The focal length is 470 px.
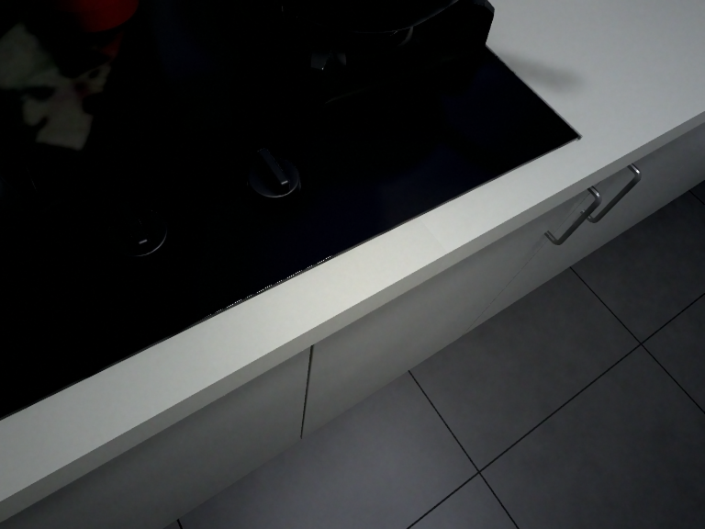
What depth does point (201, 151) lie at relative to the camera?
0.42 metres

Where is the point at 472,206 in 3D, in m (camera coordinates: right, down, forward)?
(0.109, -0.053, 0.430)

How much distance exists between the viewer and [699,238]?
150.0 centimetres

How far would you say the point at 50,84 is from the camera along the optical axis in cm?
43.5

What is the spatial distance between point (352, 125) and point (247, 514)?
87.5 cm

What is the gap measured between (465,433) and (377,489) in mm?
248

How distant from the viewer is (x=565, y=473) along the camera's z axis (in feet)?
3.62

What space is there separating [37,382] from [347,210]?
0.26 meters

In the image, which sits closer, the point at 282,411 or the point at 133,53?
the point at 133,53

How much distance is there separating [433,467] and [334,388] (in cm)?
48.6

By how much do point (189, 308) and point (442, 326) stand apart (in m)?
0.57

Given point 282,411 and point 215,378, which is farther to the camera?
point 282,411

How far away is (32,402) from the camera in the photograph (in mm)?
304

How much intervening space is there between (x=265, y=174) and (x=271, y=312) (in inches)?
4.64

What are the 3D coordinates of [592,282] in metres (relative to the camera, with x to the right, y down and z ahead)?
(0.698, 0.052, 1.371)

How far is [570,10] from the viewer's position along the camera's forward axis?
0.60 m

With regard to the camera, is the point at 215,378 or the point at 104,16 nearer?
the point at 215,378

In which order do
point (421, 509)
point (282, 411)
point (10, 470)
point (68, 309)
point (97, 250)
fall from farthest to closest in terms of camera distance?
point (421, 509), point (282, 411), point (97, 250), point (68, 309), point (10, 470)

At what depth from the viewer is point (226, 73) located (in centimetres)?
46.8

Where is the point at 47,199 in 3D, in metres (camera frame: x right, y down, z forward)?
(-0.243, -0.052, 0.376)

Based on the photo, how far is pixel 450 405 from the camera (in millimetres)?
1149

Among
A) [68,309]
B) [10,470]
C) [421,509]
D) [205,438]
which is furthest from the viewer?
[421,509]

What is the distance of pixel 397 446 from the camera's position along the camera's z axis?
1.09 metres
